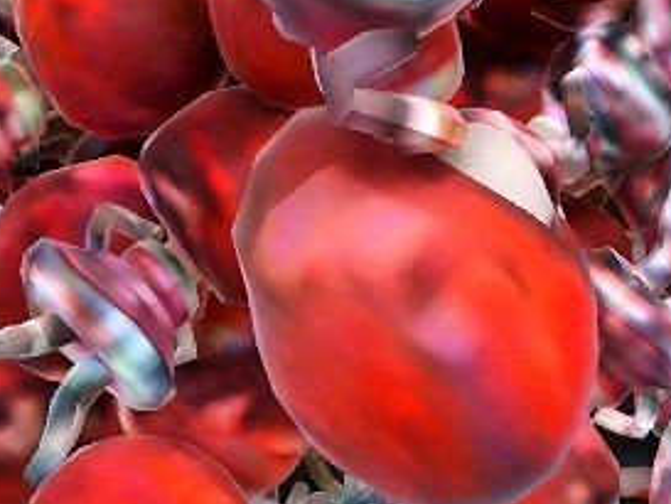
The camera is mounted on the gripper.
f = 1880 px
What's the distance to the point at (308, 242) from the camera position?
86 mm.

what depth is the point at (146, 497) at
171 mm.

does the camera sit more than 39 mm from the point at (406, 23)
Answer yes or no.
Yes.

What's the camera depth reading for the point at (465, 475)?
88 mm.

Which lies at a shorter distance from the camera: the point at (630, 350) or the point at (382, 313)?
The point at (382, 313).

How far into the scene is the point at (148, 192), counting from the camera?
170 mm.

